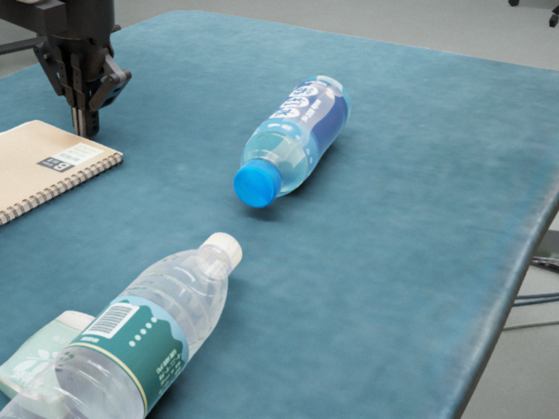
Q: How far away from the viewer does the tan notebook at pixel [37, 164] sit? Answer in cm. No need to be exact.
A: 73
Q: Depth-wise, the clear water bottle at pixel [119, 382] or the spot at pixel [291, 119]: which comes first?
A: clear water bottle at pixel [119, 382]
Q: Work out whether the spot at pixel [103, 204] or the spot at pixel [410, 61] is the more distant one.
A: spot at pixel [410, 61]
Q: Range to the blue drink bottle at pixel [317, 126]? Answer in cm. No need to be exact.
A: 70
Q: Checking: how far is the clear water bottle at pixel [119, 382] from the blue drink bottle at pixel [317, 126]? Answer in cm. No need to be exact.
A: 37
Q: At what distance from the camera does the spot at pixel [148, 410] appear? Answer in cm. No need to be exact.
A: 43
